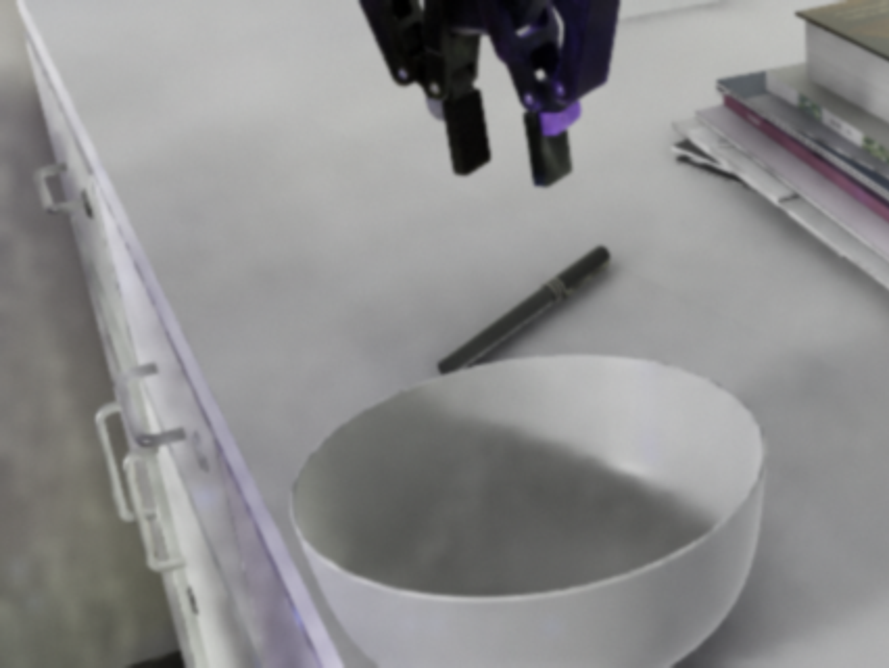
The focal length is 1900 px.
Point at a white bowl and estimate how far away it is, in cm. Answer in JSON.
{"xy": [401, 508], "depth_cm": 74.5}
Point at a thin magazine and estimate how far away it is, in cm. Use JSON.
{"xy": [825, 134], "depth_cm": 101.0}
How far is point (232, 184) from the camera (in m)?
1.17
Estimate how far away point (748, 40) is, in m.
1.29
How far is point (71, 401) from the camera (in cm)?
192.7
